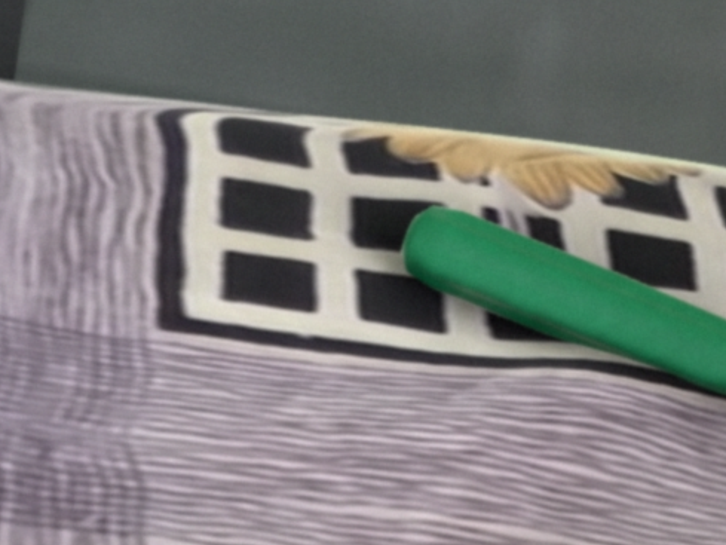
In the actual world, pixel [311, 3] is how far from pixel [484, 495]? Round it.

Looks like 1.49 m.

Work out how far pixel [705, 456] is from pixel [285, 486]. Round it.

It's about 0.07 m.

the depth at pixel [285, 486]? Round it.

Somewhere near 0.67 m.

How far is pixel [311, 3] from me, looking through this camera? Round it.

It's 2.16 m away.

